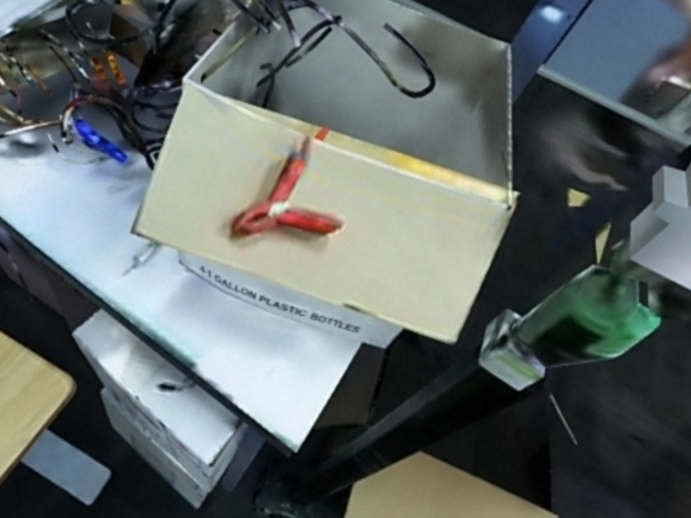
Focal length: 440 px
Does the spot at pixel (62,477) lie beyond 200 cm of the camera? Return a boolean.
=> false
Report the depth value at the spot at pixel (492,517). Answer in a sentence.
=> Seen from the camera, the spot at pixel (492,517) lies at a depth of 111.8 cm.
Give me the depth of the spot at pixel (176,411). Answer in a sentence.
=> From the viewpoint of this photo, the spot at pixel (176,411) is 71.5 cm away.
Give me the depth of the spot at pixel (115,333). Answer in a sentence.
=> Along the camera's viewing axis, the spot at pixel (115,333) is 74.6 cm out.
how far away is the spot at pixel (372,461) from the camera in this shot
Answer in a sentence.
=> The picture puts the spot at pixel (372,461) at a depth of 74.7 cm.
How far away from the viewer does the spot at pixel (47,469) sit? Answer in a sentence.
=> Relative to the camera, the spot at pixel (47,469) sits at a depth of 111.2 cm.
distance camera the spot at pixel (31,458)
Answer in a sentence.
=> The camera sees the spot at pixel (31,458) at a depth of 110.9 cm.
